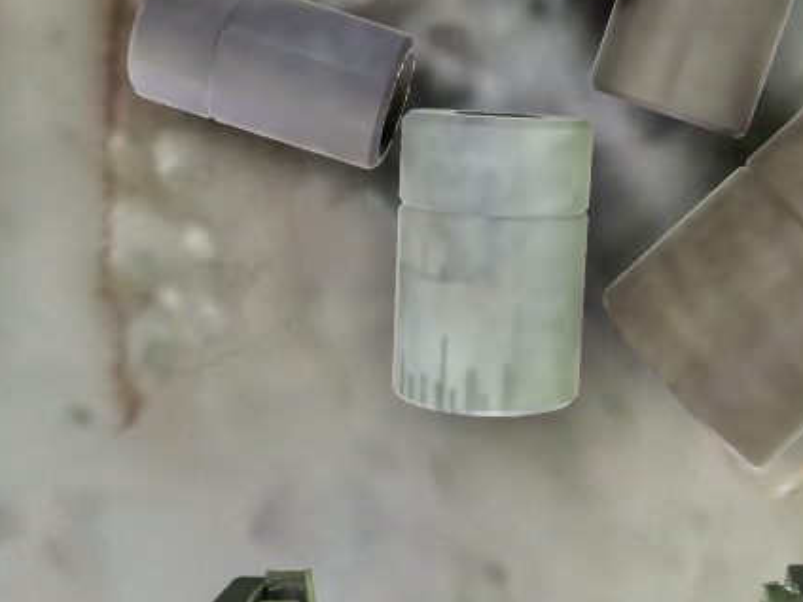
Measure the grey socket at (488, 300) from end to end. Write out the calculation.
Real size ≈ 3.9 cm
Opposite edges: (483, 416), (498, 112)
Size in pixels = √((498 - 483)² + (416 - 112)²) = 304 px
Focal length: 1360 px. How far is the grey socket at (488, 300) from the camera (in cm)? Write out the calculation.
Depth = focal length × real size / size in pixels = 1360 × 3.9 / 304 = 17.4 cm
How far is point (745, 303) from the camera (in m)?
0.166
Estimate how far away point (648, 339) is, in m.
0.169
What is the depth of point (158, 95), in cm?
17.9
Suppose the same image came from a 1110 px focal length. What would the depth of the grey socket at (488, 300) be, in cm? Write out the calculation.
Depth = focal length × real size / size in pixels = 1110 × 3.9 / 304 = 14.2 cm
